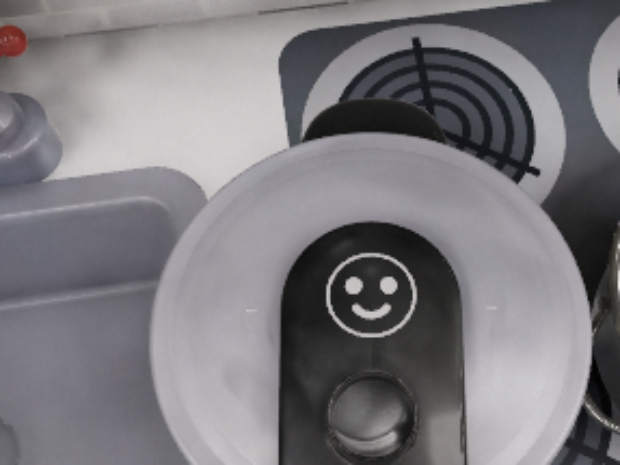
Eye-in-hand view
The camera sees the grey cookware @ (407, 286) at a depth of 0.236 meters.
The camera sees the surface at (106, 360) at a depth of 0.421 meters.
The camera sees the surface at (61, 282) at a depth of 0.428 meters.
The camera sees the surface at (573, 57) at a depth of 0.394 meters.
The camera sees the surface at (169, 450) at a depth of 0.399 meters.
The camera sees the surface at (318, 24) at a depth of 0.412 meters.
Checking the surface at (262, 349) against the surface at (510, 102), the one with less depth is the surface at (262, 349).
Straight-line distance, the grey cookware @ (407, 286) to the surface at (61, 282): 0.241 meters.
